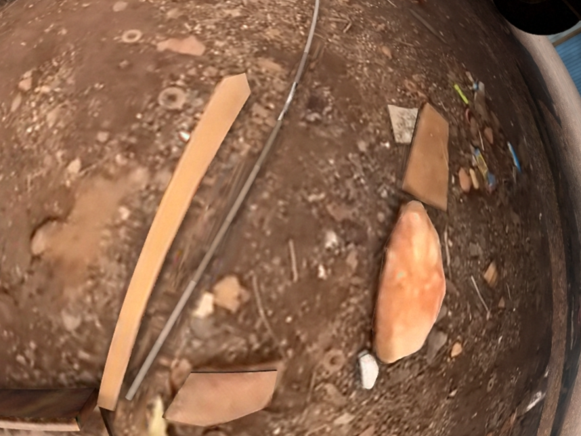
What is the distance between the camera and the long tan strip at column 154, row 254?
13.3 cm
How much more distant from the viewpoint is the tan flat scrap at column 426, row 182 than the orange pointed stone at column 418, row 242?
4.6 cm
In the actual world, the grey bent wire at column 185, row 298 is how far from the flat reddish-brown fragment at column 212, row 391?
5.4 cm
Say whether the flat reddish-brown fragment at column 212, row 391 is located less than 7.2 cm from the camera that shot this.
no
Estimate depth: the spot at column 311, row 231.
17.5 cm
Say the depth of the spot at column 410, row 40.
28.2 cm
